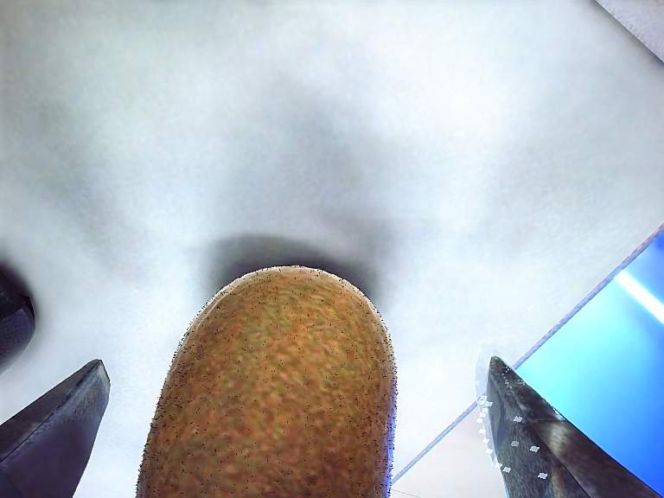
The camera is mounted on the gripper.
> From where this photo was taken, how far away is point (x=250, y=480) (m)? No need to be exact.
0.07 metres.
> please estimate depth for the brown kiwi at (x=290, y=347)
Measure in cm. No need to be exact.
8 centimetres.
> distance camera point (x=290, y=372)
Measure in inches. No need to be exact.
3 inches.
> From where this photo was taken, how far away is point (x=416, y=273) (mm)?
116 millimetres.
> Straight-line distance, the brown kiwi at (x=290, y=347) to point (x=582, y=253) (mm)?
81 millimetres.
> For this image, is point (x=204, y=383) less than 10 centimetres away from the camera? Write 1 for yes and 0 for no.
1
